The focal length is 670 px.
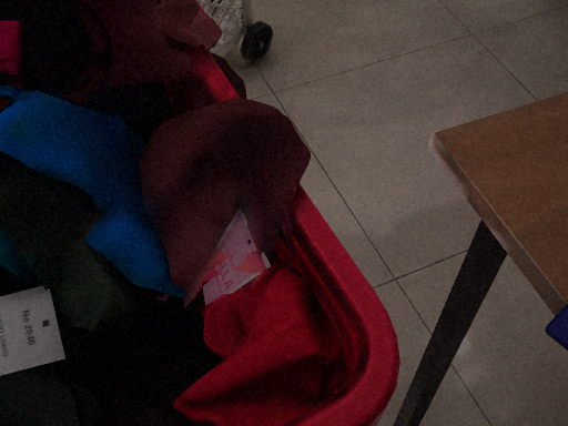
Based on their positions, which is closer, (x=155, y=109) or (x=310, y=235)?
(x=310, y=235)

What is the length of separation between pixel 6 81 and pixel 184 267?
187 millimetres

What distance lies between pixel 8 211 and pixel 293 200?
15.4 cm

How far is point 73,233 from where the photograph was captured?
1.253ft

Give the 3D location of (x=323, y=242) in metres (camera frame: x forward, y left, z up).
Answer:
(0.363, -0.021, -0.016)

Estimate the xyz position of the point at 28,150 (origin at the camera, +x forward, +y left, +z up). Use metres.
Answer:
(0.384, 0.146, 0.036)

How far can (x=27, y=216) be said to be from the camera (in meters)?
0.365

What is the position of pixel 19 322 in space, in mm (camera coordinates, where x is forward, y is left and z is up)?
(366, 143, -59)

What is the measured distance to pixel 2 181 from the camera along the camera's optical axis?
36.8 cm

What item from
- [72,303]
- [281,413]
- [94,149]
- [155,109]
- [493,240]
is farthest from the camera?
[493,240]

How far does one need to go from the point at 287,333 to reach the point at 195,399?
6.4 cm

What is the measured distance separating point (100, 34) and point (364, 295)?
0.239 meters

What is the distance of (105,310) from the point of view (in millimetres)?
355

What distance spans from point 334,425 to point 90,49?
277mm

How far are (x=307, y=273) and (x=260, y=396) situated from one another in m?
0.070

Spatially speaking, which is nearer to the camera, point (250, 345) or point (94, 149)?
point (250, 345)

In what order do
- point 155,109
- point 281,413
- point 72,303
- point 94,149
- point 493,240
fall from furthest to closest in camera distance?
point 493,240 > point 155,109 > point 94,149 > point 72,303 > point 281,413

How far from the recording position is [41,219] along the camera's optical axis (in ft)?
1.213

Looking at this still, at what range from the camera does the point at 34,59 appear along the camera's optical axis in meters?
0.420

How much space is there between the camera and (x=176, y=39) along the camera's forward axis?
45.4cm

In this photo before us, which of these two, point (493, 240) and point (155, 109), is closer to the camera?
point (155, 109)

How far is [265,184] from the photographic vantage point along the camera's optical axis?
0.388 meters

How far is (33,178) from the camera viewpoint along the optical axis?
0.381 m
